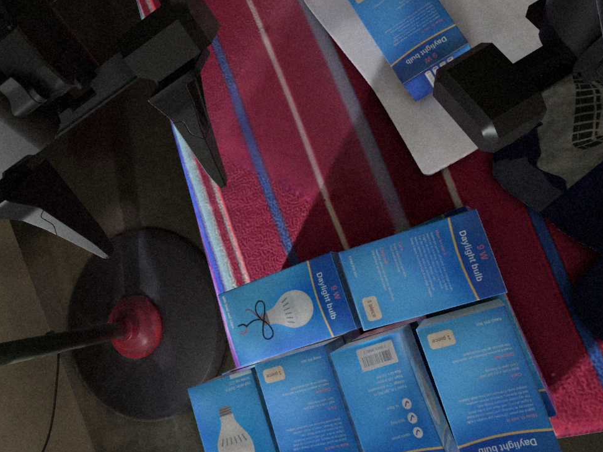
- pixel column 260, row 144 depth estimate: 0.64 metres
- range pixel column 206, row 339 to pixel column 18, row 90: 1.32 metres
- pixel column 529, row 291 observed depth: 0.54 metres
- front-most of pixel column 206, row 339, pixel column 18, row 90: pixel column 18, row 90
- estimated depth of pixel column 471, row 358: 0.42 metres
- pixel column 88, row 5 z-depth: 1.70 metres
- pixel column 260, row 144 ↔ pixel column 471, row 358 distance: 0.34 metres
